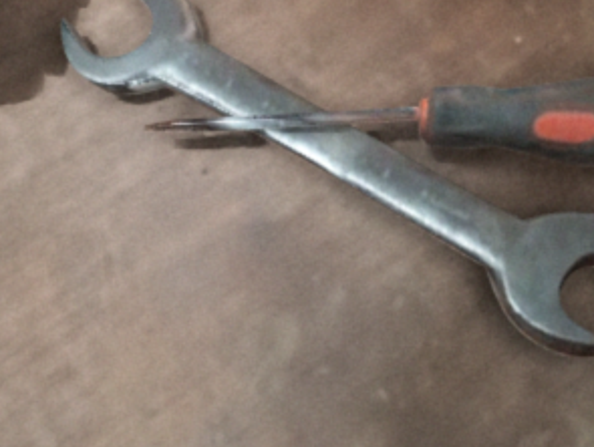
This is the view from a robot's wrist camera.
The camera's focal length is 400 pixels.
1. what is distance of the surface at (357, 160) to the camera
14.2 centimetres
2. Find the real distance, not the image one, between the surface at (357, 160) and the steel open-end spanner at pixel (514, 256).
6.6 centimetres
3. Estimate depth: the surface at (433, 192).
13.6 centimetres
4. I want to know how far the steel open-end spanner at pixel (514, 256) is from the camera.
13.0 centimetres
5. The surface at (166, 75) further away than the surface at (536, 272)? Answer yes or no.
Yes
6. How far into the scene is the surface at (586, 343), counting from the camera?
12.5 centimetres
